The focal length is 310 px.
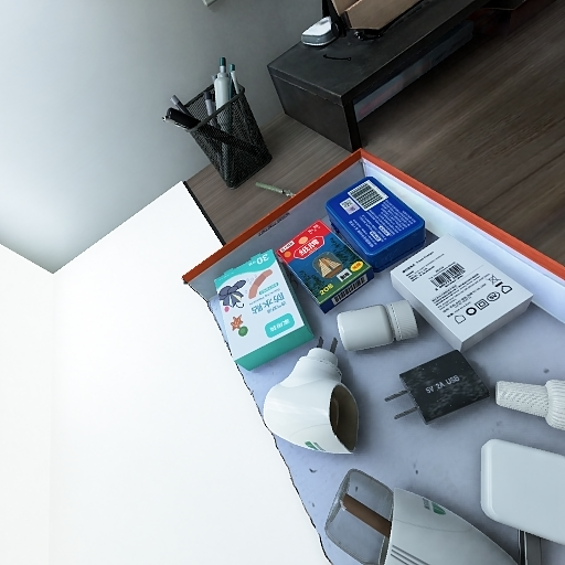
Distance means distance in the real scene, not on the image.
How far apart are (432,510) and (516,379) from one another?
0.102m

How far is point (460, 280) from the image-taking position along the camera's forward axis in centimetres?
22.1

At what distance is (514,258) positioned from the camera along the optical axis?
8.19 inches

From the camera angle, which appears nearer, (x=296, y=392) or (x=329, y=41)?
(x=296, y=392)

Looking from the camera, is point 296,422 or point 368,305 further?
point 368,305

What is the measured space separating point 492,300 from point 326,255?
0.134 metres

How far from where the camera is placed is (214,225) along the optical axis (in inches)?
16.07

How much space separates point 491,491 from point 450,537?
3.6 centimetres

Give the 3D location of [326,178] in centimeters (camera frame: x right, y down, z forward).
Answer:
(4.3, -10.4, 30.7)

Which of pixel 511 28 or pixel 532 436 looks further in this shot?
pixel 511 28

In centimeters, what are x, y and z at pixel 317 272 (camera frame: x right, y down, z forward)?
(3.2, -1.0, 28.0)

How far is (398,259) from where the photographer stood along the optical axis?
27.1 cm

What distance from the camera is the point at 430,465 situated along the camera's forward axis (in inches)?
7.54

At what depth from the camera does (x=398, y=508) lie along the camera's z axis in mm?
151

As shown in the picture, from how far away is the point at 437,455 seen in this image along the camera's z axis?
193 mm

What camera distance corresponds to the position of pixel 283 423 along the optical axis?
0.652 feet

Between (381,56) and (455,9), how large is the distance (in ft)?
0.294
